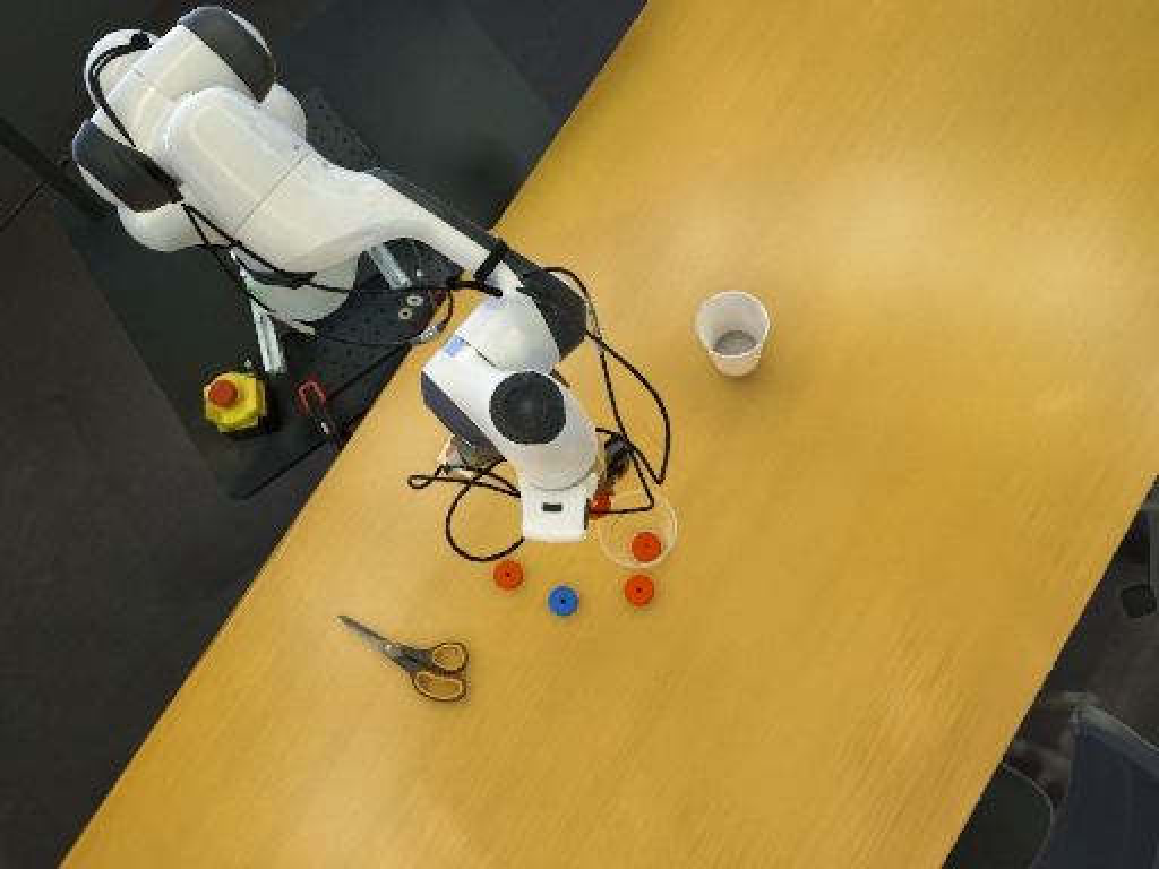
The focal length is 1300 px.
> What is the depth value of the clear cup located at x=619, y=535, in m? Format: JSON
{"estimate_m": 1.63}
> Measure the width of the emergency stop box from the image. I need it in m. Format: JSON
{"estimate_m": 0.10}
> What's the camera depth reading for the white cup located at x=741, y=320, in m? Format: JSON
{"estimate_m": 1.69}
